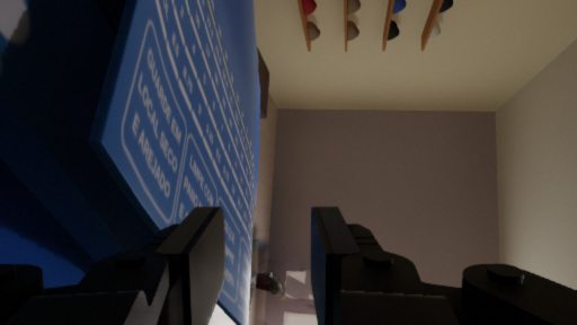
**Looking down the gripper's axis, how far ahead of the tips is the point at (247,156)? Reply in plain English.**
Still 0.273 m.

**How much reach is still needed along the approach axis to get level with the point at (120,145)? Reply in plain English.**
Estimated 0.019 m.

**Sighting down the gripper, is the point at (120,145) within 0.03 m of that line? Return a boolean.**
False

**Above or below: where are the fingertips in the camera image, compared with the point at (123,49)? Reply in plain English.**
The fingertips appear below the point at (123,49) in the camera image.

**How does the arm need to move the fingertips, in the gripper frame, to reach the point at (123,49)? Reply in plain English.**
Move 0.043 m to the left, 0.053 m up and 0.025 m forward.

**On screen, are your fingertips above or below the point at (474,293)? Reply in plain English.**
The fingertips appear above the point at (474,293) in the photo.

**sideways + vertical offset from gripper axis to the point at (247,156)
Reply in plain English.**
The sideways and vertical offset from the gripper's axis to the point at (247,156) is 0.031 m to the left and 0.015 m down.

